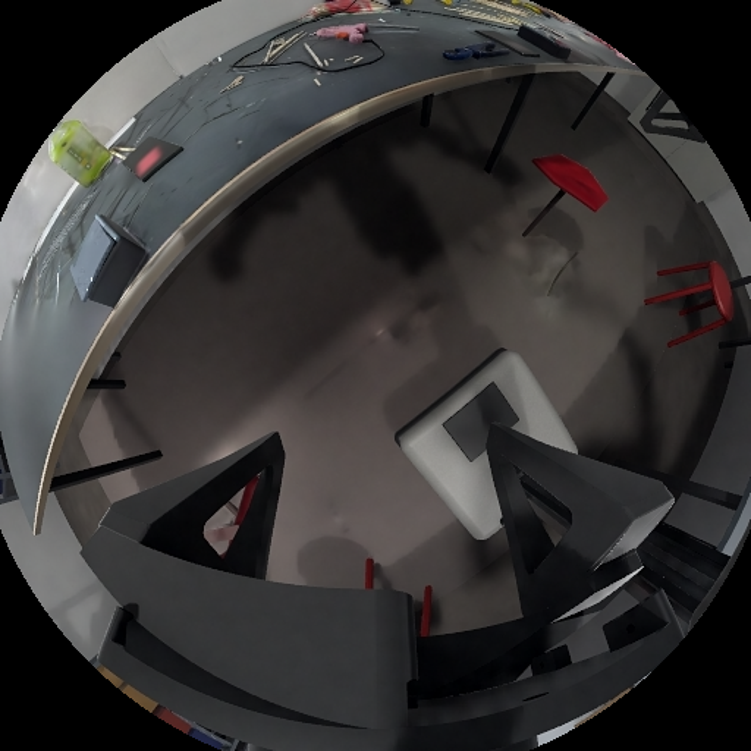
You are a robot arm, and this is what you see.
axial distance tip to the spot at pixel (253, 137): 27.8 cm
the blue-grey box at (116, 263) left or right of hand: left
fingertips to the blue-grey box at (116, 263) along approach axis: 16.4 cm
the spot at pixel (308, 128) forward separation from the fingertips along the tool axis: 27.4 cm
distance camera to the spot at pixel (110, 272): 21.4 cm
required lateral move for the spot at pixel (308, 128): left
